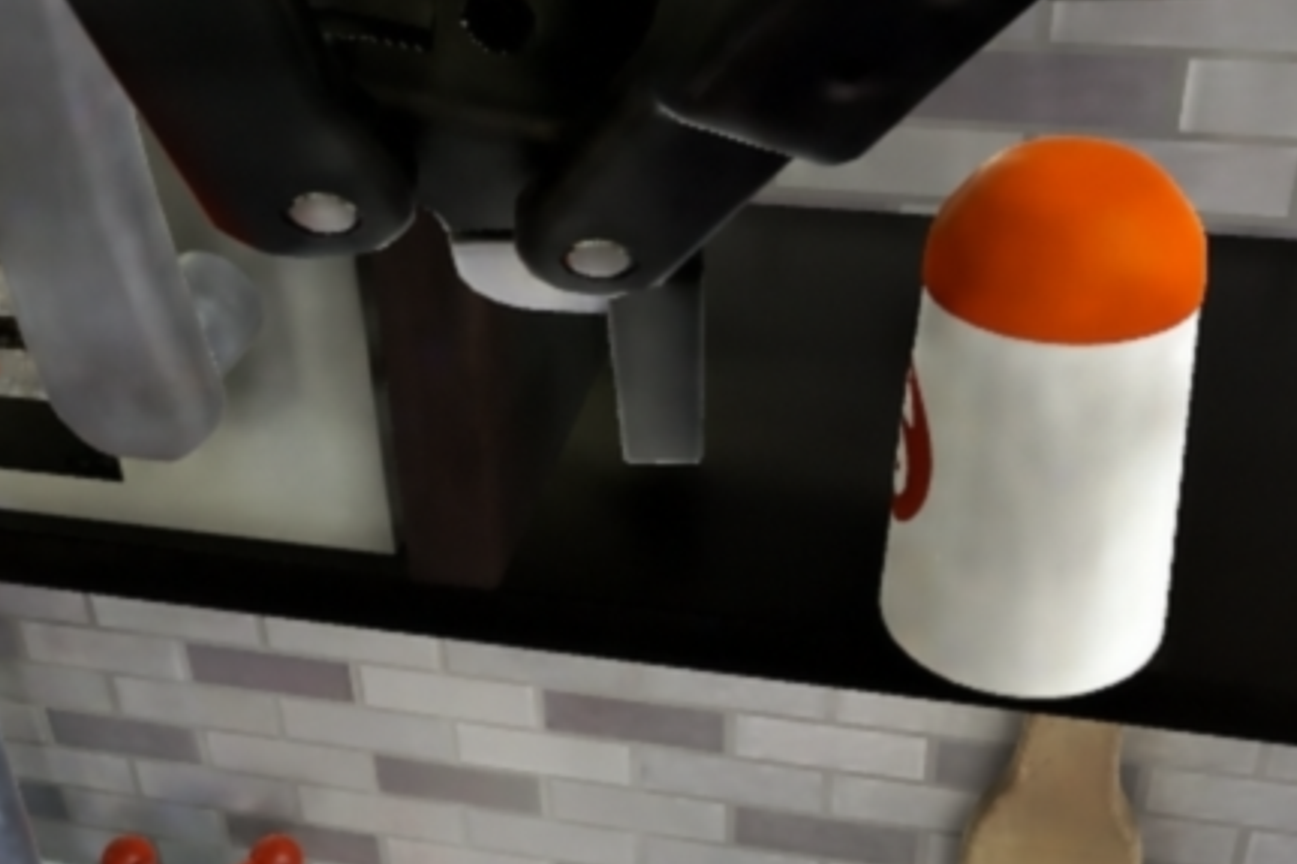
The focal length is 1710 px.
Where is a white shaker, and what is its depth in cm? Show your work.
Location: (1015, 428)
Edges: (1011, 695), (1079, 138)
Size in pixels = sqrt((1079 - 1011)^2 + (695 - 138)^2) = 561 px
Physical size: about 6.1 cm
Depth = focal length * physical size / size in pixels = 1710 * 6.1 / 561 = 18.6 cm
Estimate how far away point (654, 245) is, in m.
0.115
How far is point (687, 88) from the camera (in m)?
0.094
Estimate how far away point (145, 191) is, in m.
0.173
